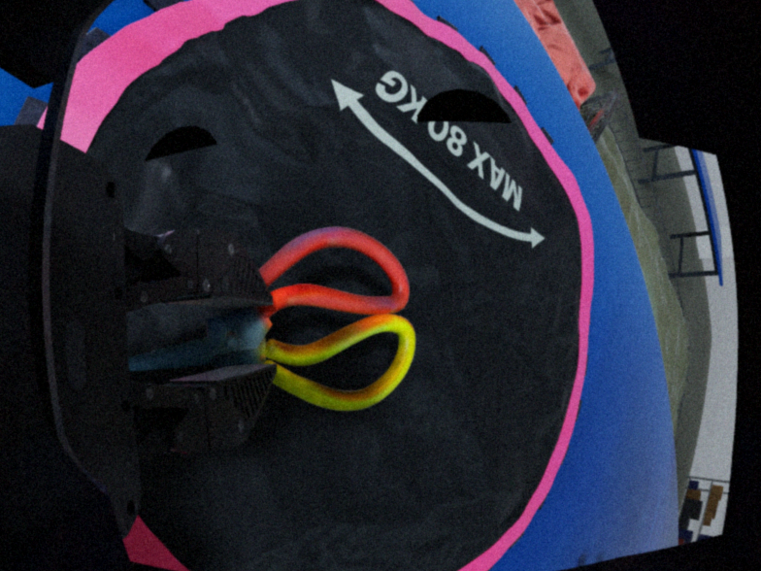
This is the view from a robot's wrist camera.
In the left-right direction, the spot at (182, 467) is displaced from the claw by 70 mm to the left.
From the end effector fingertips to the spot at (519, 207) it is 404 mm.
Compared with the jaws, the spot at (181, 492) is off to the left.
The spot at (182, 467) lies ahead of the gripper tips, along the gripper axis, by 27 mm.
